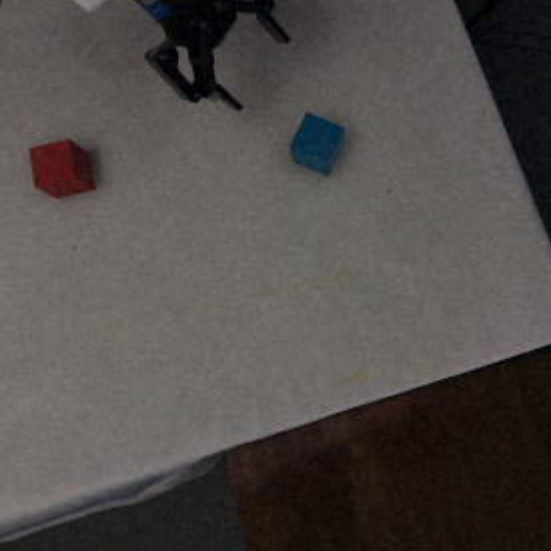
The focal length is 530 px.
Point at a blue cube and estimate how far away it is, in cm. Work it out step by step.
Pixel: (315, 133)
Edges: (306, 166), (328, 122)
Size in the image = sqrt((328 - 306)**2 + (166 - 122)**2) = 49 px
Actual size ~ 6.0 cm
Distance from the camera = focal length * actual size / size in the image = 530 * 6.0 / 49 = 64.9 cm
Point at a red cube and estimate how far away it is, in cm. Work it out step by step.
Pixel: (63, 163)
Edges: (55, 142), (67, 196)
Size in the image = sqrt((67 - 55)**2 + (196 - 142)**2) = 55 px
Actual size ~ 6.7 cm
Distance from the camera = focal length * actual size / size in the image = 530 * 6.7 / 55 = 64.6 cm
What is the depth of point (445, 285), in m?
0.637
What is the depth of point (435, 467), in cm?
62.1
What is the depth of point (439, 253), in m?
0.645
